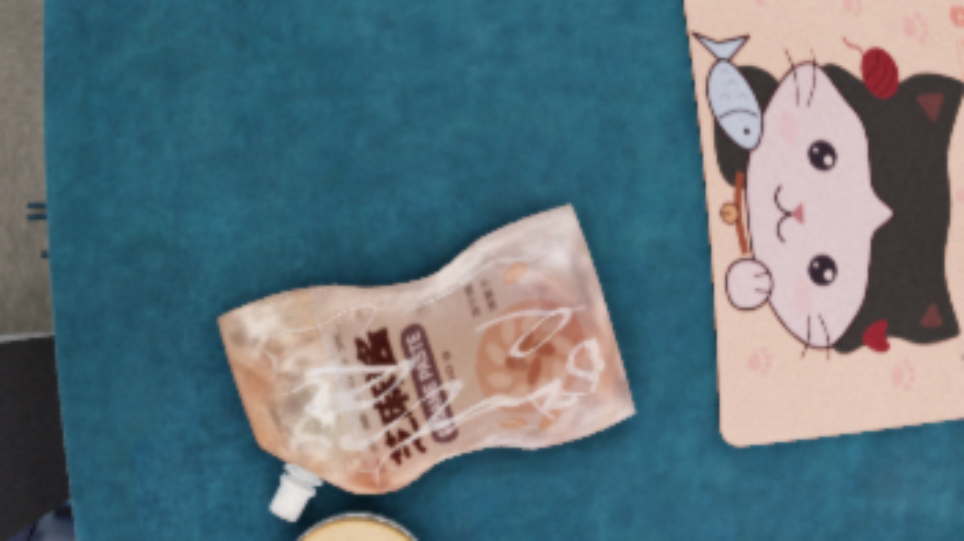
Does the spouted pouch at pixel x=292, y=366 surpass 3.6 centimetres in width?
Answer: Yes.
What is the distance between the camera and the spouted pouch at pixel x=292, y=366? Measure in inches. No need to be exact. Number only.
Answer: 16
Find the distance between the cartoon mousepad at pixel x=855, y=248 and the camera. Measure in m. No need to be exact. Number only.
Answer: 0.42
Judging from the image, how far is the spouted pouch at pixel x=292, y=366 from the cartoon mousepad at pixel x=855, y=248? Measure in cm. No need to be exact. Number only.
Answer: 30
